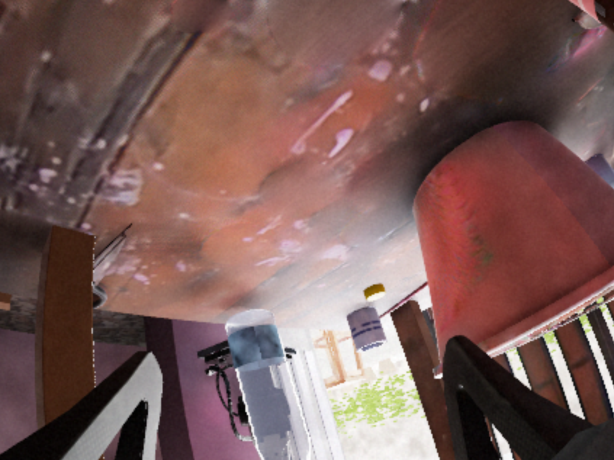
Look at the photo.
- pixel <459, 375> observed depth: 0.089 meters
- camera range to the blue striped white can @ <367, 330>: 0.551 meters
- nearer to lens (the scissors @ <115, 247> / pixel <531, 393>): Pixel <531, 393>
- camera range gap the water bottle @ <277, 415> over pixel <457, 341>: 0.242 meters
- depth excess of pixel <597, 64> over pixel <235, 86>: 0.038 meters
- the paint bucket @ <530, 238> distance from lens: 0.194 meters
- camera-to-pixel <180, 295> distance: 0.363 meters
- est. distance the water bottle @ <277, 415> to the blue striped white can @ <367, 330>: 0.254 meters
